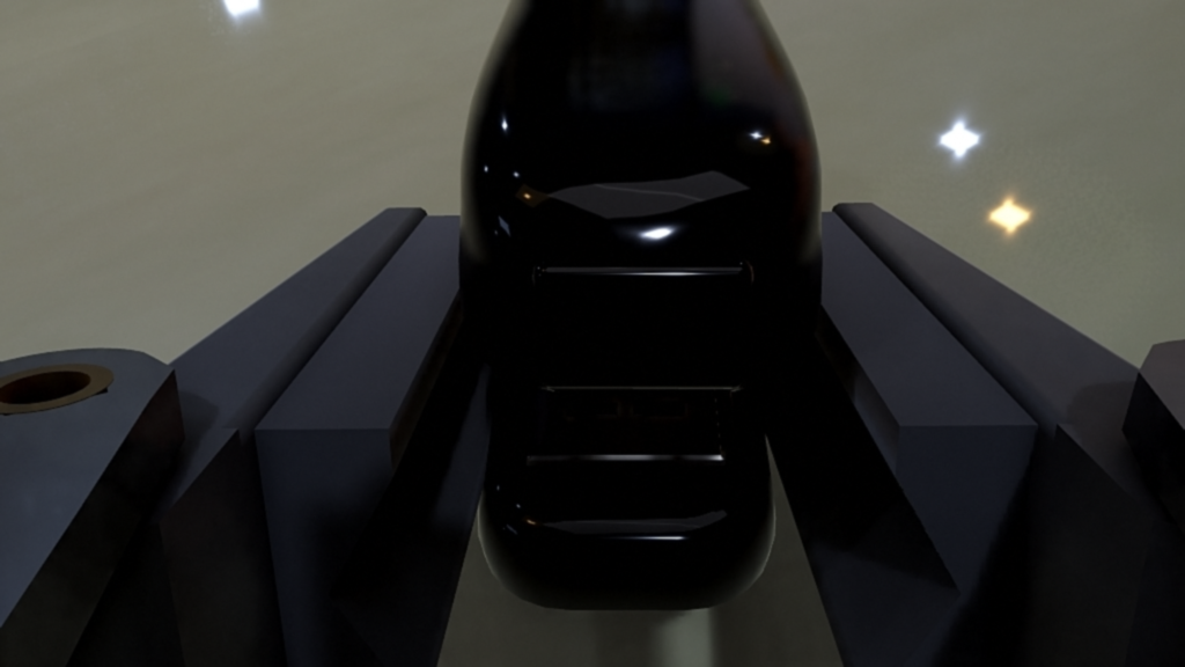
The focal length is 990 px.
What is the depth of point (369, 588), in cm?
6.3
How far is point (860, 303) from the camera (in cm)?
7.4
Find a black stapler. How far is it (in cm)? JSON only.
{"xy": [626, 177], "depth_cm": 5.8}
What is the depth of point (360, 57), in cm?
24.0
